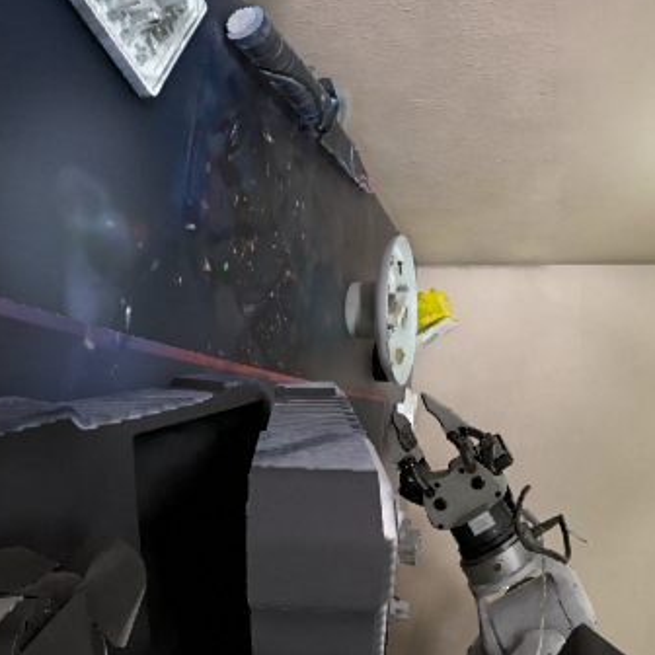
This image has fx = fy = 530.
1. what is distance between the white ceiling lamp holder at column 361, row 310 and the dark cylinder at column 248, row 34
[m] Return JSON.
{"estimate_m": 0.272}
2. Work out how far the dark cylinder at column 248, row 34 is from the camera's viewpoint. [m] Return JSON.
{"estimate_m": 0.264}
3. I'm trying to tell which is farther from the camera, the white ceiling lamp holder at column 361, row 310 or the spot at column 303, row 540. Return JSON.
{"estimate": "white ceiling lamp holder at column 361, row 310"}
